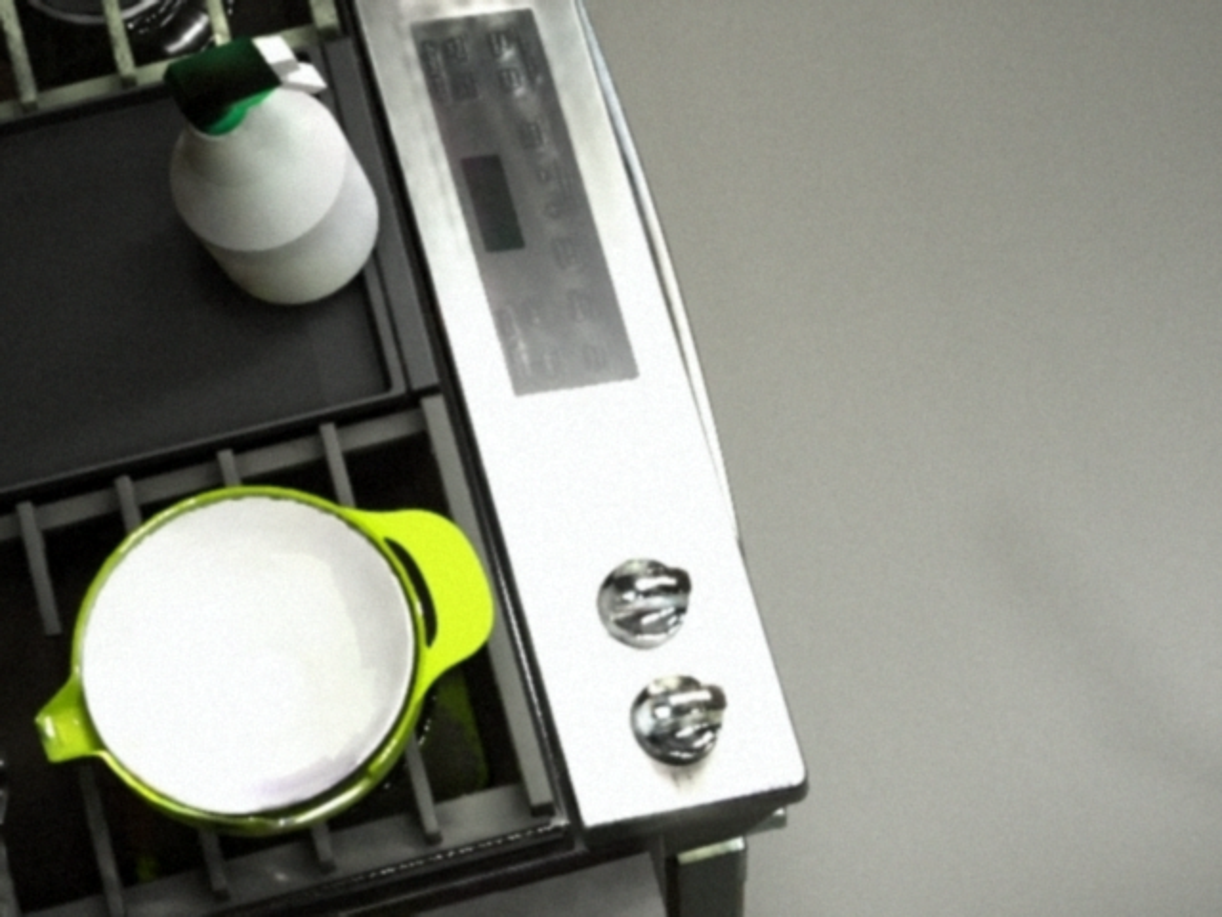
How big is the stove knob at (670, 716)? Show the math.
True size: about 5.1 cm
Edge pixels: (632, 703), (719, 734)
Apparent size = sqrt((719 - 632)^2 + (734 - 703)^2) = 92 px
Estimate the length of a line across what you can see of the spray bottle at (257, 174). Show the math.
True size: about 10.0 cm
Edge pixels: (177, 211), (343, 136)
Apparent size = sqrt((343 - 177)^2 + (211 - 136)^2) = 182 px
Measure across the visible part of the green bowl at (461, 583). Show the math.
True size: about 19.2 cm
Edge pixels: (101, 568), (417, 721)
Apparent size = sqrt((417 - 101)^2 + (721 - 568)^2) = 351 px
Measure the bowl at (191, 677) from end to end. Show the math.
True size: about 17.6 cm
Edge pixels: (82, 656), (414, 656)
Apparent size = 414 - 82 = 332 px
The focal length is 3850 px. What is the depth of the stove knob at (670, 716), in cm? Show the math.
Depth = focal length * true size / apparent size = 3850 * 5.1 / 92 = 213.4 cm
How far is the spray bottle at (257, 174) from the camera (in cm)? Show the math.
Depth = focal length * true size / apparent size = 3850 * 10.0 / 182 = 211.5 cm
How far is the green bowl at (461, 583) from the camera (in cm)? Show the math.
Depth = focal length * true size / apparent size = 3850 * 19.2 / 351 = 210.6 cm
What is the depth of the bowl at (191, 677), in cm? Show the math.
Depth = focal length * true size / apparent size = 3850 * 17.6 / 332 = 204.1 cm
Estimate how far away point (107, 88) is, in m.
2.25
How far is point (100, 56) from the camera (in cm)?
230.7
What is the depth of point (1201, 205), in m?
3.24
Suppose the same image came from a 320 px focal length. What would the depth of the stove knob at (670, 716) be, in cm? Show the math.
Depth = focal length * true size / apparent size = 320 * 5.1 / 92 = 17.7 cm
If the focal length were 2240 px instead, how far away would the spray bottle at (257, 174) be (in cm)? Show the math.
Depth = focal length * true size / apparent size = 2240 * 10.0 / 182 = 123.1 cm
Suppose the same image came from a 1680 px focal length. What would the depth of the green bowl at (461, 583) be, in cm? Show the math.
Depth = focal length * true size / apparent size = 1680 * 19.2 / 351 = 91.9 cm
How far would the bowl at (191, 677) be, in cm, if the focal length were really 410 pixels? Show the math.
Depth = focal length * true size / apparent size = 410 * 17.6 / 332 = 21.7 cm
